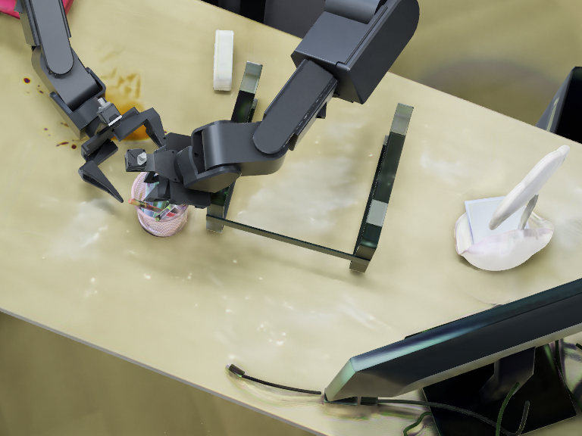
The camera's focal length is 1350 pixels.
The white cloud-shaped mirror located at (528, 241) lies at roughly 2.06 m from the camera.
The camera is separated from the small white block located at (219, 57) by 2.13 m.
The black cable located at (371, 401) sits 2.02 m from the camera.
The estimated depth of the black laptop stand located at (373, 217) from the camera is 1.98 m.
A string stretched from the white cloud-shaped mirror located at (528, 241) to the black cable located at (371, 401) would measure 0.34 m.
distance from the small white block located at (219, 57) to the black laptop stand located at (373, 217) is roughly 0.38 m
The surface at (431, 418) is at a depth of 2.03 m.
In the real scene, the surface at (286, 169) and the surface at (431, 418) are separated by 0.45 m, point to point.
